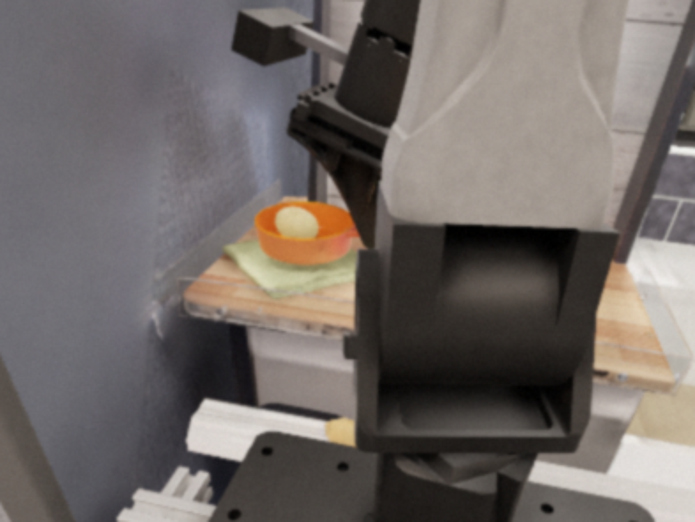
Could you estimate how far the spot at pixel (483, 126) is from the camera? 143 millimeters
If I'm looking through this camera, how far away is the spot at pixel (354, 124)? 402 millimeters
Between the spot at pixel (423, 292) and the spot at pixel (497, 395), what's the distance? 69 millimeters
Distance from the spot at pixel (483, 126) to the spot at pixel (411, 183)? 23 millimeters
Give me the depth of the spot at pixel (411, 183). 149 millimeters
